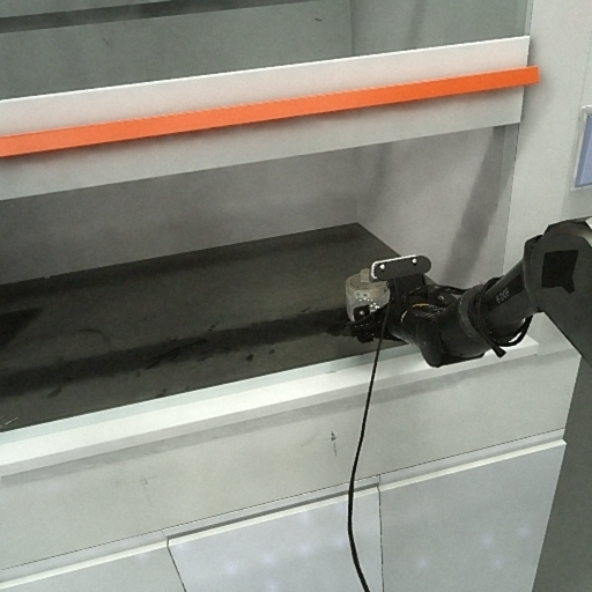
[request] Check which of point (67, 454) and point (412, 463) is farther from the camera.
[reply] point (412, 463)
[request] Give me the depth of the cabinet door located at (511, 505). Answer in inches. Leave out the unit.
[reply] 33.2
[request] Taking point (553, 82) as the closer one, how much farther is point (301, 226)? Answer in inches. Leave out the unit.
[reply] 31.4
[request] How far off is point (553, 82) from the cabinet door located at (511, 505)? Answer in inches. Leave out the unit.
[reply] 30.4
[request] From where this photo was taken, how far away is point (557, 541)? Answer in inches. Leave out the unit.
[reply] 48.0
[request] Checking: how far is point (67, 454) from point (301, 226)? Answer in inches. Leave out the unit.
[reply] 36.6
[request] Estimate the distance from the camera to point (273, 305). Answer in inches. Leave out the unit.
[reply] 35.4
[request] Judge whether point (397, 168) lies more than 54 in away from the camera. True or false?
[reply] False
